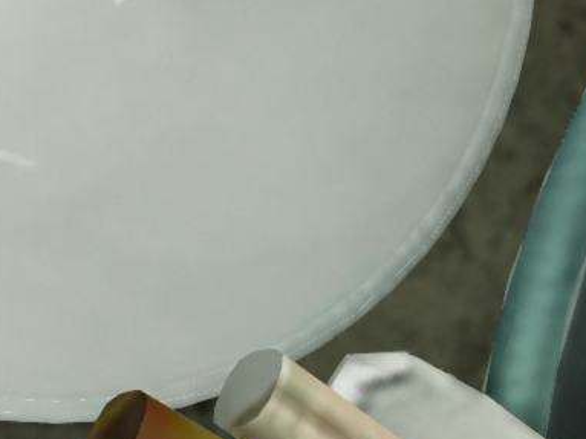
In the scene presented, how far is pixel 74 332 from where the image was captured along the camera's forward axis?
1.639 feet

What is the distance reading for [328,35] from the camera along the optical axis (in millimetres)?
525

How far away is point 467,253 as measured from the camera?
559 millimetres

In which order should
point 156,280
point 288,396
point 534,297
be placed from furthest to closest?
point 156,280, point 534,297, point 288,396

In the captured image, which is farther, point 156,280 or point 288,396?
point 156,280

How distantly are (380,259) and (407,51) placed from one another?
0.034 m

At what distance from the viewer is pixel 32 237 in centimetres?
52.4

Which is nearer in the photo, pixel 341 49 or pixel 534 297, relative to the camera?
pixel 534 297

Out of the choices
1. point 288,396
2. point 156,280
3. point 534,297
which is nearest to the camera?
point 288,396

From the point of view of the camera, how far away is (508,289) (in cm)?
44.3

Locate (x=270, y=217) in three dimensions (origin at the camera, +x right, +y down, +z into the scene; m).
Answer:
(-0.003, 0.000, 0.513)

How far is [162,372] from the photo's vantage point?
0.483m

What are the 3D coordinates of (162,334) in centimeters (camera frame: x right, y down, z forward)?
(-1.6, 1.4, 49.6)

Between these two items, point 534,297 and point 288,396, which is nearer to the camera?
point 288,396

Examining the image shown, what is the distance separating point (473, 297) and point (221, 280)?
63mm

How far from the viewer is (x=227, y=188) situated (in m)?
0.522

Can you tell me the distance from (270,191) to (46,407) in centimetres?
5.6

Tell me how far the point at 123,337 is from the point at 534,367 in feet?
0.240

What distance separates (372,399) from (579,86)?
146 mm

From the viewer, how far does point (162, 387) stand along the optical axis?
0.479m

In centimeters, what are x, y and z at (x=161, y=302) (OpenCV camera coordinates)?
(-1.6, 1.0, 50.5)

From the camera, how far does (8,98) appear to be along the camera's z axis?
0.537 metres
